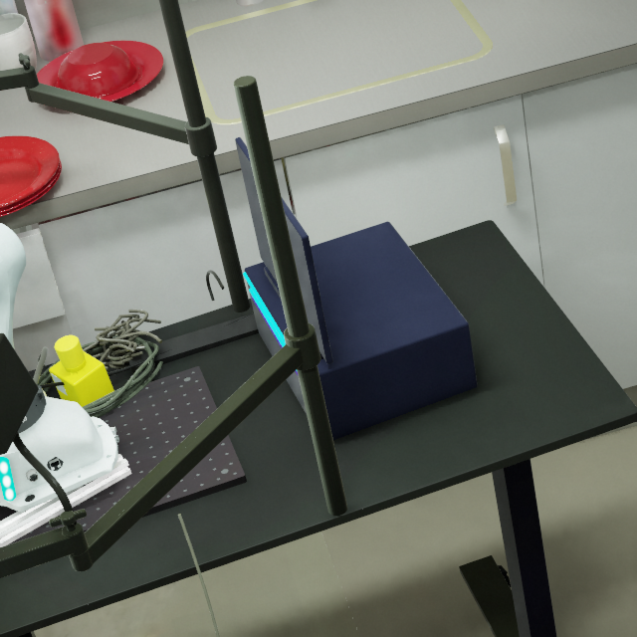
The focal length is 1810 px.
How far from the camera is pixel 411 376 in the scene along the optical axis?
265.8 centimetres

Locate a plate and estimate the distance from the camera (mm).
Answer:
[154,63], 3485 mm

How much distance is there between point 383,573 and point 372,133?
35.38 inches

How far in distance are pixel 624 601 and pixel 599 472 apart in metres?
0.376

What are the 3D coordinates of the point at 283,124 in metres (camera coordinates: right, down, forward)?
(-0.063, -0.347, 3.241)

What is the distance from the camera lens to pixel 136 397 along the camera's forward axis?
2836 mm

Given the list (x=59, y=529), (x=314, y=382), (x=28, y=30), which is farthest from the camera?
(x=28, y=30)

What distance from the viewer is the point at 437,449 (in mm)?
2609

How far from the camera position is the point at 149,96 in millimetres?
3420

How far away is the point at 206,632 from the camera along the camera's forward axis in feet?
11.632

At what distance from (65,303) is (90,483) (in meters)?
0.742

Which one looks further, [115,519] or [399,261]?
[399,261]

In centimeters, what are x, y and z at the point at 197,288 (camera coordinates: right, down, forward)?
(-22.5, -5.7, 336.9)

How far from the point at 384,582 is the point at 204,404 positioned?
3.044 ft

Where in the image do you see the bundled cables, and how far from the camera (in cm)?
(107,403), 280.5 cm

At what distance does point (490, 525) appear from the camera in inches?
143.83

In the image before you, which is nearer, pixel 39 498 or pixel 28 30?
pixel 39 498

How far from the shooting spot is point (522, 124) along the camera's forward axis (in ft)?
10.950

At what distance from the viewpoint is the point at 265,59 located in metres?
3.462
